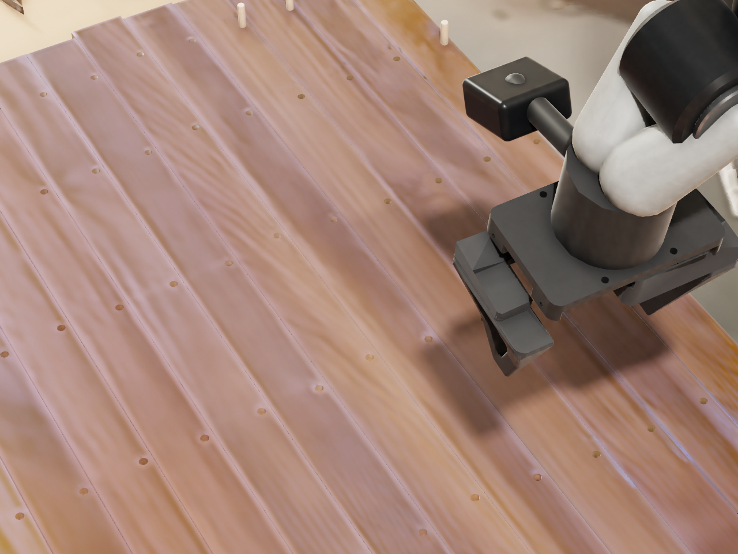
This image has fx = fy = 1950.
The range from the camera to the spot at pixel (x=701, y=146) is 0.872 meters.
When the brown slat at (x=313, y=229) and the spot at pixel (x=602, y=171) are compared by camera distance, the farther is the brown slat at (x=313, y=229).
Of the two, the spot at pixel (x=210, y=44) and the spot at pixel (x=693, y=33), the one nearest the camera is the spot at pixel (x=693, y=33).
Comparing the spot at pixel (x=164, y=367) and the spot at pixel (x=95, y=78), the more distant object is the spot at pixel (x=95, y=78).
The range from the camera to the spot at pixel (x=669, y=148) is 0.880 meters.
The estimated distance from the brown slat at (x=313, y=229) to the spot at pixel (x=693, y=33) is 0.476 meters.
